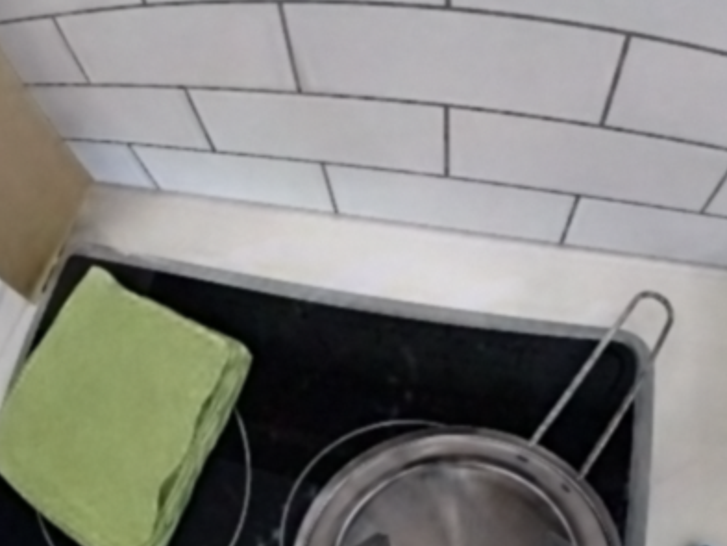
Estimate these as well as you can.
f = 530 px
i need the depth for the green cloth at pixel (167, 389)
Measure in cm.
About 19.1 cm.
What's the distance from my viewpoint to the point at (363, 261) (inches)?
Looks like 8.6 in.
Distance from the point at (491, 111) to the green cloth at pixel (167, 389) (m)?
I'd say 0.151 m.
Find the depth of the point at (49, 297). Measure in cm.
22.9 cm or so.
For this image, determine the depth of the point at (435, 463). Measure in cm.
That's 17.3 cm.
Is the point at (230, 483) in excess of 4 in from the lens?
Yes
